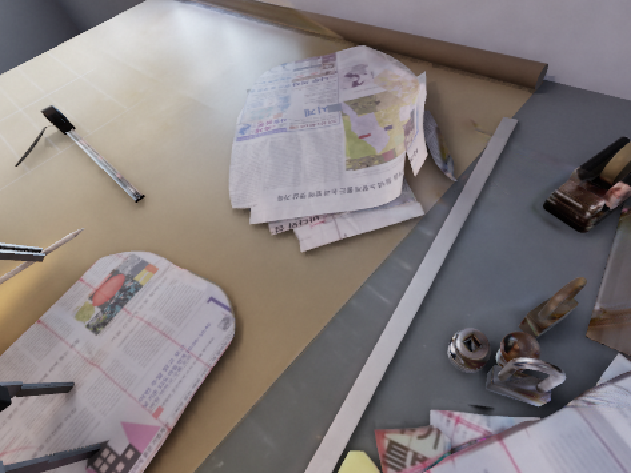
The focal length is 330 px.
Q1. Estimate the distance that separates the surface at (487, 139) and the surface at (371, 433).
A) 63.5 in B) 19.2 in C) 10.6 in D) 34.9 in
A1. B

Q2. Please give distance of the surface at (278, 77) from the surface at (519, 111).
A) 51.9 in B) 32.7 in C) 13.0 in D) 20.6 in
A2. D

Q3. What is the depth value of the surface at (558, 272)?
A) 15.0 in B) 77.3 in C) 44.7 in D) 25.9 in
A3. A

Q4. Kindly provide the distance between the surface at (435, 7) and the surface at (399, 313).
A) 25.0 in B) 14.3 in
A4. A

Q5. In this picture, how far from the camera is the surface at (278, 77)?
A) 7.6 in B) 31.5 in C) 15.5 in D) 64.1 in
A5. B

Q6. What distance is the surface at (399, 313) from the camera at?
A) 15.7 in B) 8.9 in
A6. A

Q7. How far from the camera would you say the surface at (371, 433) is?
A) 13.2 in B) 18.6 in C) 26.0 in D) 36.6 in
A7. A

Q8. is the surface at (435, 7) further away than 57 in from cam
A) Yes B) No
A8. B

